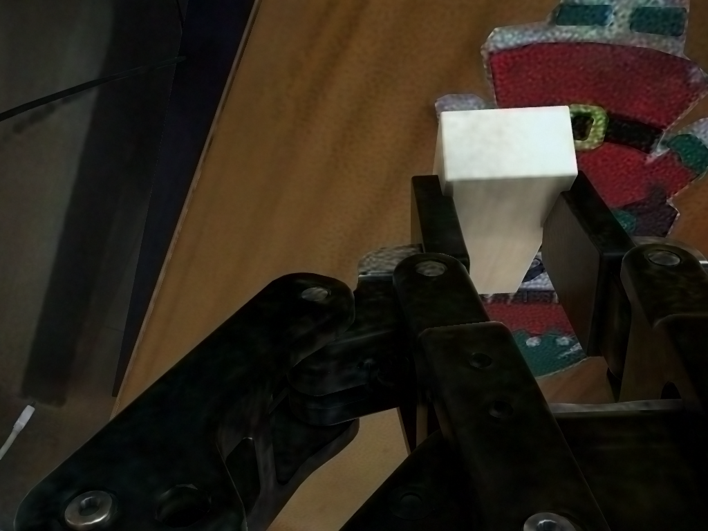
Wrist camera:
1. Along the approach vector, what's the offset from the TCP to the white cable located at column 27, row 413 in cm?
Still 24.5 cm.
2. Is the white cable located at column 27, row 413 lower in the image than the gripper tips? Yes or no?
Yes.
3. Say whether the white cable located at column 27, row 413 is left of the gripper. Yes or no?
Yes.
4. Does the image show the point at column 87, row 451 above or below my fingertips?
In the image, the point at column 87, row 451 is below the fingertips.
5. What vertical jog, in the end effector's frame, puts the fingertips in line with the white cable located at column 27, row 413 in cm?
Should be 25.4 cm down.
